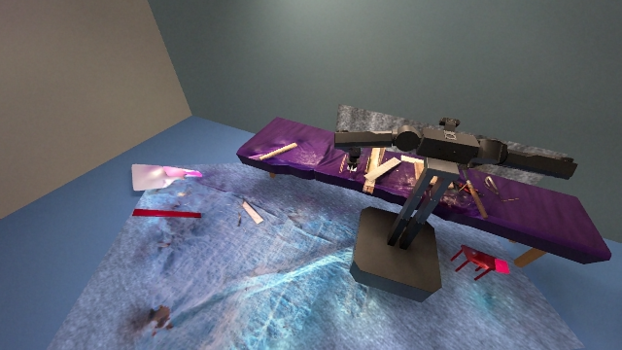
which one is more distant the pale wooden board @ (x=371, y=177) or the spot at (x=485, y=154)
Use a full sentence.

Between the pale wooden board @ (x=371, y=177) and the spot at (x=485, y=154), the greater distance from the camera belongs to the pale wooden board @ (x=371, y=177).

Give me the depth of the spot at (x=385, y=137). Tell me briefly.

The spot at (x=385, y=137) sits 1.19m from the camera.

What distance separates the red stool @ (x=477, y=255) from the camera? Tell me briefly.

From the lens, the red stool @ (x=477, y=255) is about 1.63m away.

Depth reading at the spot at (x=412, y=253)? Tell me briefly.

The depth of the spot at (x=412, y=253) is 1.61m.

Let me know whether the spot at (x=438, y=170) is farther from the camera than 0.6m.

Yep

Does the spot at (x=374, y=233) lie farther from the camera than the spot at (x=567, y=167)?

Yep

